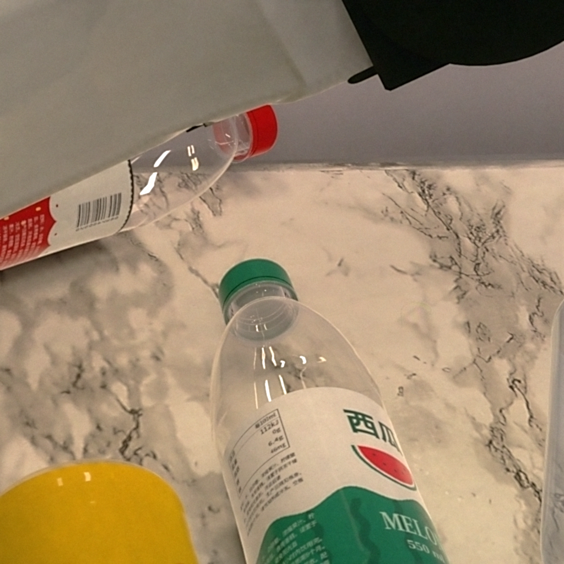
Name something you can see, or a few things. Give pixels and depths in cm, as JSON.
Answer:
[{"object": "clear plastic bottle", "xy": [268, 431], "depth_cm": 46.8}]

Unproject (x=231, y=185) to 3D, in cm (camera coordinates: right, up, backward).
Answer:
(-2.5, 4.8, -70.0)

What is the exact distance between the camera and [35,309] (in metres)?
0.592

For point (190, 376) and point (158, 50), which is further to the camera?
point (190, 376)

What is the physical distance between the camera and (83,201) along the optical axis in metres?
0.593

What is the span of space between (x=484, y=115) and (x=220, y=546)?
38.6 cm

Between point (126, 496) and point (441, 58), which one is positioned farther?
point (126, 496)

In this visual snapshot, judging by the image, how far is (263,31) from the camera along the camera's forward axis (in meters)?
0.308

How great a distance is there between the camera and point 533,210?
73.0 cm

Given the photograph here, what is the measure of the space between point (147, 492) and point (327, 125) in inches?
15.60

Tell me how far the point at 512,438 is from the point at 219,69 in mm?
301

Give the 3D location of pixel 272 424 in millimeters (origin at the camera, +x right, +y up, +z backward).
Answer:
(-3, -48, -469)

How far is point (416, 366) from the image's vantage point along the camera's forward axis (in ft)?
1.978

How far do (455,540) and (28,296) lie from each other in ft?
0.691

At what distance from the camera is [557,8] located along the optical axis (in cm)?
29.5

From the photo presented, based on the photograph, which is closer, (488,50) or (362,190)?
(488,50)

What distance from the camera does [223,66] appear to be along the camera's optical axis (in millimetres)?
316

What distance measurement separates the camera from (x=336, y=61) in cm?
31.3
